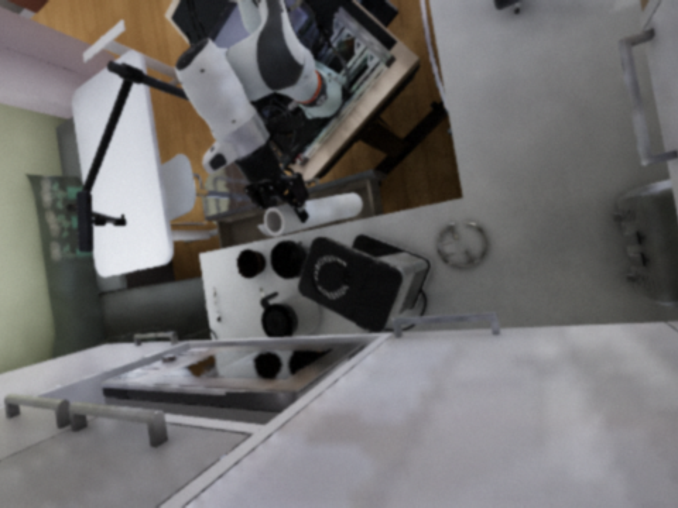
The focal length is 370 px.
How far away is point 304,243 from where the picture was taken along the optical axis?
1396 mm

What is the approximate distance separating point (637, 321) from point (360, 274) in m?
0.691

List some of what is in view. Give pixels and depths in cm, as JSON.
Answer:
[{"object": "carafe", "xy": [302, 311], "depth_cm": 129.7}, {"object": "white paper towel roll", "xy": [329, 210], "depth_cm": 82.2}]

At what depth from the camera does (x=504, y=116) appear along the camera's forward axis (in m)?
1.101

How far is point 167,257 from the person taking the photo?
197.1 cm

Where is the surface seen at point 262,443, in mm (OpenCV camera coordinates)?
(-77, 184, 353)

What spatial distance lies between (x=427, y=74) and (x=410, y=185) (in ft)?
1.943

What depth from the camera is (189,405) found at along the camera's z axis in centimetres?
59.6

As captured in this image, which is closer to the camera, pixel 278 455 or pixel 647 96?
pixel 278 455

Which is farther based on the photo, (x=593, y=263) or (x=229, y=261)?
(x=229, y=261)

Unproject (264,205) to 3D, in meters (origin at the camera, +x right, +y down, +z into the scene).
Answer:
(-0.159, -0.101, 0.759)

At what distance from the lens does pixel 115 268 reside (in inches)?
85.85

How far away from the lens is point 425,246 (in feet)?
3.978

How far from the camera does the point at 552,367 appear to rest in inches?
18.18

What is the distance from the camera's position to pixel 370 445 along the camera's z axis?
1.083 feet

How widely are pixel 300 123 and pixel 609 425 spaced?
605 millimetres

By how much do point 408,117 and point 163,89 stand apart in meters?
1.368
